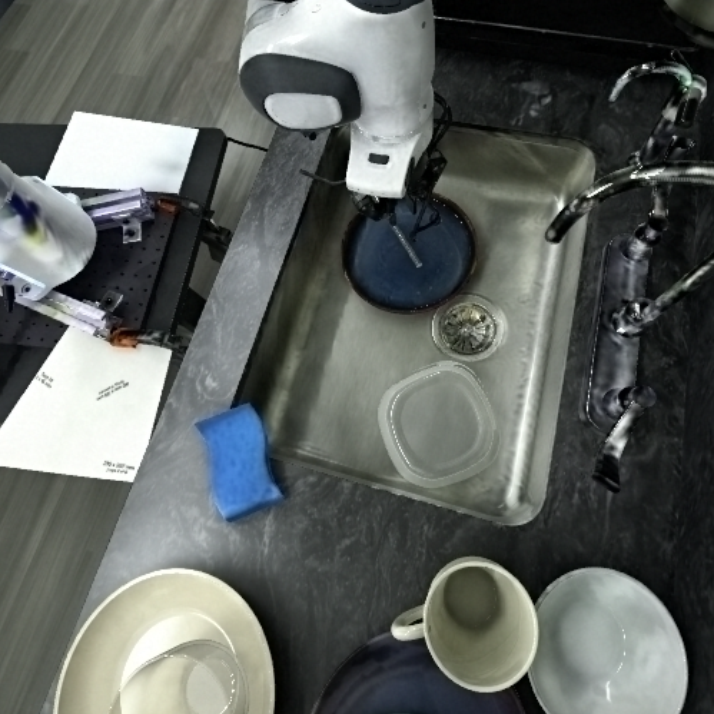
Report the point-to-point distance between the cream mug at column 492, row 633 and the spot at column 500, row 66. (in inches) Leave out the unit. 29.5
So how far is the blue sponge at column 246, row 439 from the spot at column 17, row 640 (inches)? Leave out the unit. 54.2
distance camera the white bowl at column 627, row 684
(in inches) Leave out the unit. 17.2
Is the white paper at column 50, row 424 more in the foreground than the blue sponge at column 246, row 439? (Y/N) N
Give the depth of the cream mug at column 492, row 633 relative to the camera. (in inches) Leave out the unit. 17.9
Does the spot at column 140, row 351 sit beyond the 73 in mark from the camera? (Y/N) N
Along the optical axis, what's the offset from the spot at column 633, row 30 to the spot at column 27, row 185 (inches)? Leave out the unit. 3.8
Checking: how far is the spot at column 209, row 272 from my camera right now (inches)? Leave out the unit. 63.9
